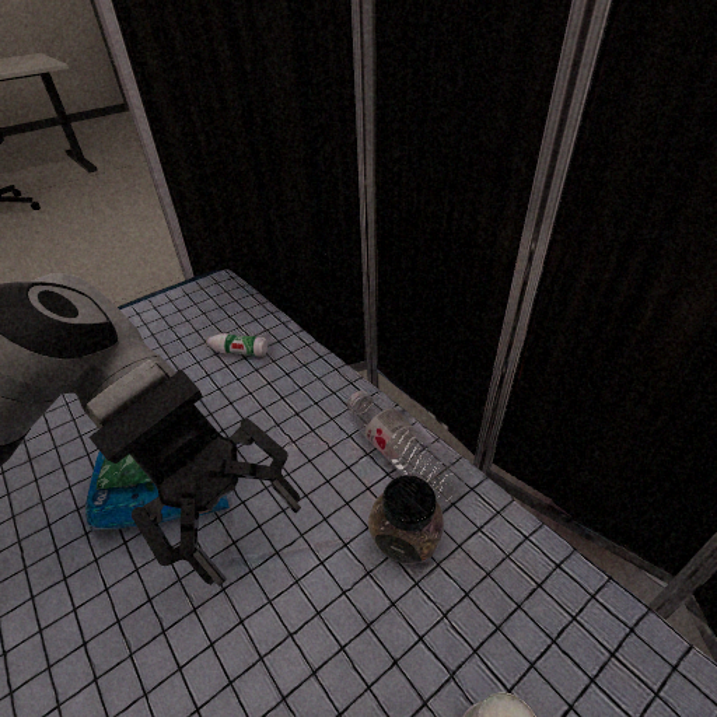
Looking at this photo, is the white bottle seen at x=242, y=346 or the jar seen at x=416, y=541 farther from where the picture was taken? the white bottle
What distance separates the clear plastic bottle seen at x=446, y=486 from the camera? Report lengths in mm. 613 mm
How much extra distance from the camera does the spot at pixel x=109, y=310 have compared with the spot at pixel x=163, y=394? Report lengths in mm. 66 mm
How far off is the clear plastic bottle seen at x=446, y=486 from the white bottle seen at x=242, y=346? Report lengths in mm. 472 mm
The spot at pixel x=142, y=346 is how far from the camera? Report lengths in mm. 475 mm
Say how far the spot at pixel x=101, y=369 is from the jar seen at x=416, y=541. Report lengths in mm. 382 mm
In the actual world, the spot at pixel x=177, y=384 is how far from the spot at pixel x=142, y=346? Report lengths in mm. 92 mm
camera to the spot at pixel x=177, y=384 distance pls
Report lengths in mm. 413 mm
